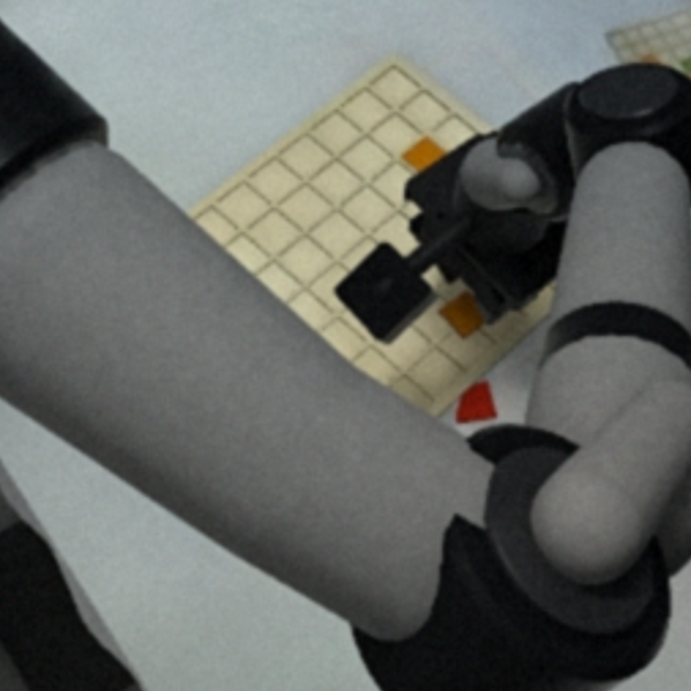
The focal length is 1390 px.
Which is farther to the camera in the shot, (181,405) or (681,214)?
(681,214)

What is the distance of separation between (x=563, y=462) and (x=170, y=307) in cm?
13.6

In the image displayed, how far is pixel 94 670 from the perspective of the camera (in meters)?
1.338

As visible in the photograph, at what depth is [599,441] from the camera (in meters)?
0.436

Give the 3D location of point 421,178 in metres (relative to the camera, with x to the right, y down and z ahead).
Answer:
(0.045, -0.098, 0.814)

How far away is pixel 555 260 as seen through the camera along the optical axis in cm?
79.3

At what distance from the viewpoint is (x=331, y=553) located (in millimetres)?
406

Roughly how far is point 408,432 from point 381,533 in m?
0.031

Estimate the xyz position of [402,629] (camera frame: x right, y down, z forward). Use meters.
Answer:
(0.017, 0.084, 0.418)

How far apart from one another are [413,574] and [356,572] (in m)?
0.017

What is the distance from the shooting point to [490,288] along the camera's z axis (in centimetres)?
80.0

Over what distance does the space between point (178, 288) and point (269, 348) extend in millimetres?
31

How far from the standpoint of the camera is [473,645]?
405 millimetres

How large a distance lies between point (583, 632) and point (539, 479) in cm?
5.0

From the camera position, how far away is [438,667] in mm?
417

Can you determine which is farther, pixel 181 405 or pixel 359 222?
pixel 359 222

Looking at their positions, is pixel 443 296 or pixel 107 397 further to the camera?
pixel 443 296

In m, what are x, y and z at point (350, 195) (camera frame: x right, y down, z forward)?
(0.004, -0.102, 0.939)

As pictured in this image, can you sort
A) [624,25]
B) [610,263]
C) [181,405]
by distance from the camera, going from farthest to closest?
[624,25] > [610,263] > [181,405]

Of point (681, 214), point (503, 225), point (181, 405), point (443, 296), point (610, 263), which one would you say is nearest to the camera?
point (181, 405)

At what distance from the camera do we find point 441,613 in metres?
0.409

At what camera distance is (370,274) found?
769mm

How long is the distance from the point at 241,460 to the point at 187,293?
0.050m
